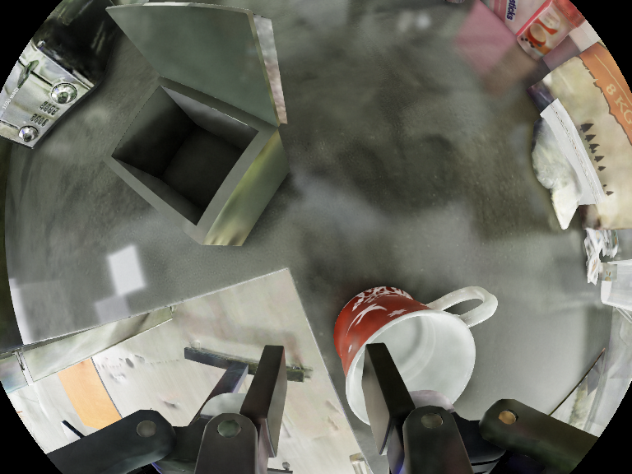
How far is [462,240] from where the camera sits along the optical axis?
0.724 feet

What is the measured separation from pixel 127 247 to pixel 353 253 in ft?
0.829

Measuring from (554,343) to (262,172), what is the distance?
1.537 ft

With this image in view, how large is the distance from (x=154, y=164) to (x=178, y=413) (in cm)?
159.1

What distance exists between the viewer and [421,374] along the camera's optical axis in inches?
6.64

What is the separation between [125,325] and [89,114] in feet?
2.513

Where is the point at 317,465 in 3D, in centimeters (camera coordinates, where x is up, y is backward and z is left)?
(-142.9, -101.2, -0.8)

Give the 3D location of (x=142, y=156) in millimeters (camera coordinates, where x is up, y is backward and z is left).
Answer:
(75, -173, 161)

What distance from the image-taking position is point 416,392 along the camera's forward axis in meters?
0.054

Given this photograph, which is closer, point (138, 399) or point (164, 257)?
point (164, 257)

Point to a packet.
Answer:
[558, 132]

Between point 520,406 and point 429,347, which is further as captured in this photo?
point 429,347

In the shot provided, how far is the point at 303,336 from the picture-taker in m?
1.060

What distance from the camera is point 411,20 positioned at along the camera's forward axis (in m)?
0.237

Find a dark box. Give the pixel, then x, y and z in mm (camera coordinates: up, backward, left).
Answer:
[180,129], at (110, -200, 138)

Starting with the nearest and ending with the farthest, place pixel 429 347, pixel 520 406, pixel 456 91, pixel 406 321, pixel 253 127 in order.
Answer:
pixel 520 406 → pixel 253 127 → pixel 429 347 → pixel 406 321 → pixel 456 91

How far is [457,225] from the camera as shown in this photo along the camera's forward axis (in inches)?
8.72

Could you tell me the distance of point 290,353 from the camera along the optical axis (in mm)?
1055

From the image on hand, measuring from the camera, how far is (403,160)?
22.4cm
